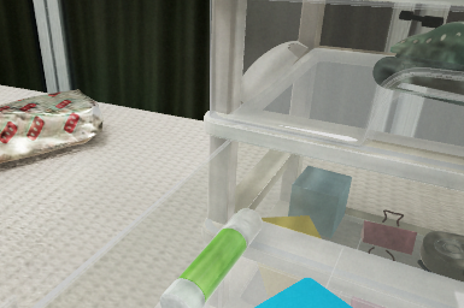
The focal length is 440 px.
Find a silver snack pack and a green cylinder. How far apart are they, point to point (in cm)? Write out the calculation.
Silver snack pack: pixel (69, 118), depth: about 46.4 cm
Green cylinder: pixel (198, 279), depth: about 17.5 cm
Offset in the image plane: about 15.2 cm
Depth offset = 46.4 - 17.5 = 28.9 cm
Straight-line distance = sqrt(offset in the image plane^2 + depth offset^2) = sqrt(15.2^2 + 28.9^2) = 32.7 cm
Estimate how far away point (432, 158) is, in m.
0.161
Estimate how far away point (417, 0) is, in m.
0.137
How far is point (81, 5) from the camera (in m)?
0.667
